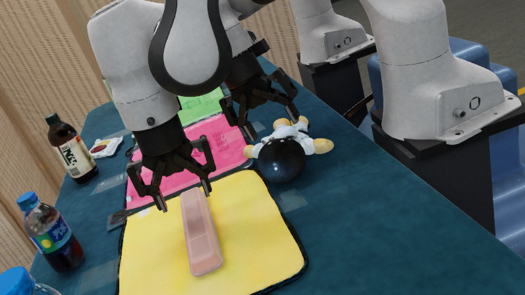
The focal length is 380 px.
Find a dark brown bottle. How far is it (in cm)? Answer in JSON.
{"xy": [76, 154], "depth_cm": 94.0}
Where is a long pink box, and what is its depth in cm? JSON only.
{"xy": [198, 240], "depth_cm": 60.1}
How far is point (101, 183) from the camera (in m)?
0.946
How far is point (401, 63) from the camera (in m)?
0.621
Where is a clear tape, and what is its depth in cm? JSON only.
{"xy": [105, 272], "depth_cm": 65.2}
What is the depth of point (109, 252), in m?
0.697
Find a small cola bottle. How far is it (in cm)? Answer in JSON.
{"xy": [55, 251], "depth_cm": 65.7}
